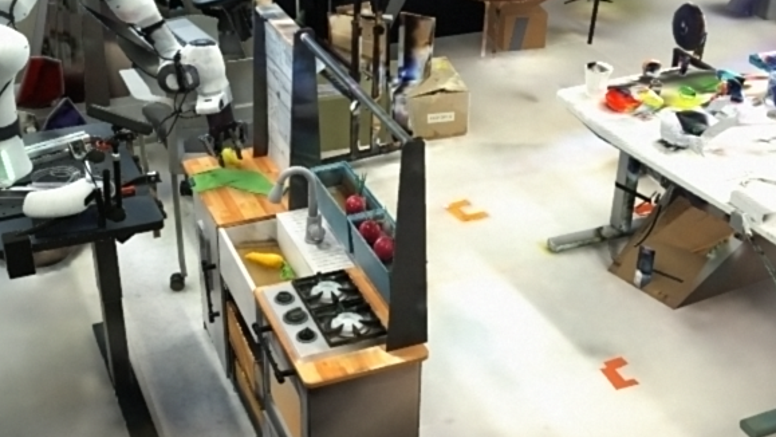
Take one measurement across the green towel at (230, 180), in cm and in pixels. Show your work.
Physical span ≈ 23.5 cm
Opposite edges: (187, 178), (270, 183)
Apparent span = sqrt((270 - 187)^2 + (183 - 178)^2) = 83 px
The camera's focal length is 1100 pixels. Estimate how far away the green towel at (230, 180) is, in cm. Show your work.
Depth = focal length * physical span / apparent span = 1100 * 23.5 / 83 = 311.4 cm
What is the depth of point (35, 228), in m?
2.506
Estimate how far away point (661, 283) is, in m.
3.681
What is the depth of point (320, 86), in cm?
456.3
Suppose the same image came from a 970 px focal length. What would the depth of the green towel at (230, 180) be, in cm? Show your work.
Depth = focal length * physical span / apparent span = 970 * 23.5 / 83 = 274.6 cm
